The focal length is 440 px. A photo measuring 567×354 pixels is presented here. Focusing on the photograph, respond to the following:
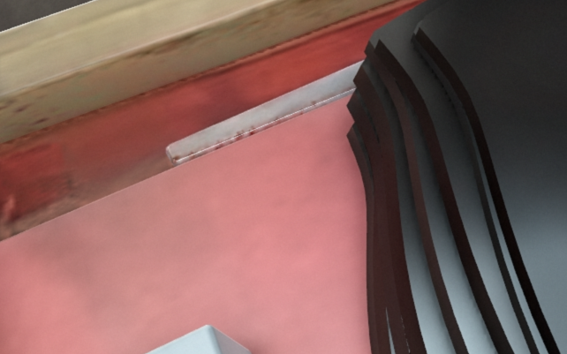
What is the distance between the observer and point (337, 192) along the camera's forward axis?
0.419ft

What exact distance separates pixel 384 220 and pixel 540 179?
36mm

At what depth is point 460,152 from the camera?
8.4 cm

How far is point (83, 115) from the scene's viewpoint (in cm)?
15.8

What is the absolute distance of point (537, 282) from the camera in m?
0.07

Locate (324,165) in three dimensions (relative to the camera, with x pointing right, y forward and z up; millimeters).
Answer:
(12, 133, 3)

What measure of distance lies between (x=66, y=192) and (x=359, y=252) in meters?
0.10

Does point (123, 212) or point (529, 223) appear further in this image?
point (123, 212)

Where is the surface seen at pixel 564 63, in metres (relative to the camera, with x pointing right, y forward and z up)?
(0.054, 0.084, 0.022)

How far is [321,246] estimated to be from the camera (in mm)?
121

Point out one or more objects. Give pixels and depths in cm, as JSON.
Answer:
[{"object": "sole", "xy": [367, 178], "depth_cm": 12.3}]

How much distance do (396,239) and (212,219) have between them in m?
0.06

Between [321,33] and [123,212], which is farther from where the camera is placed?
[321,33]

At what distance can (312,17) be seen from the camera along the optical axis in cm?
15.8

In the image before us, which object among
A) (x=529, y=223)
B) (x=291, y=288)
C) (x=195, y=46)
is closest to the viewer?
(x=529, y=223)

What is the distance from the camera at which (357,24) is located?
0.16 meters

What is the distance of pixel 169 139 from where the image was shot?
149mm

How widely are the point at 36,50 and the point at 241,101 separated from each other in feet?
0.22
